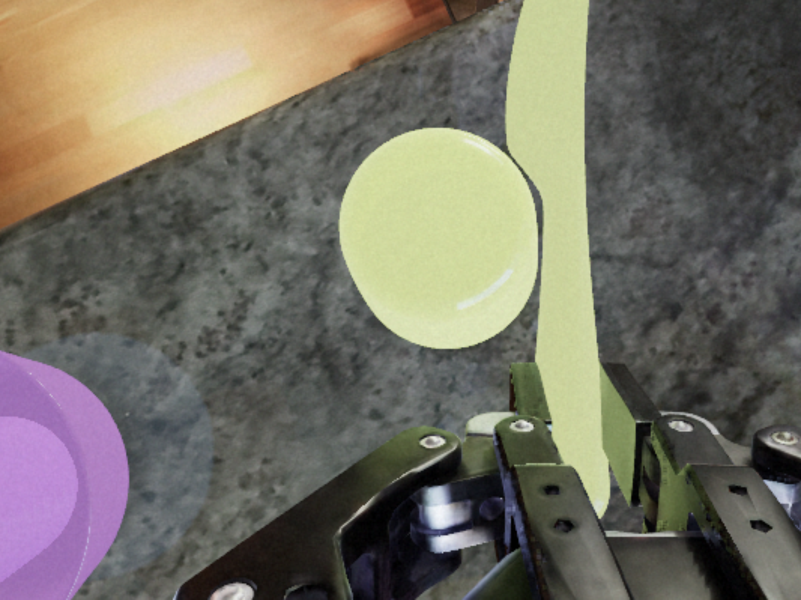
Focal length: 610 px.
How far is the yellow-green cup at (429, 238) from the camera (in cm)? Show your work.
Physical size ≈ 5.6 cm
Opposite edges: (340, 238), (538, 238)
Apparent size = 538 - 340 = 198 px
Distance from the camera = focal length · physical size / apparent size = 610 · 5.6 / 198 = 17.3 cm
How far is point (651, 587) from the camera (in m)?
0.083
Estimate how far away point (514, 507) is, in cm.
9.5
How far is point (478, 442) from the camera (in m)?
0.130
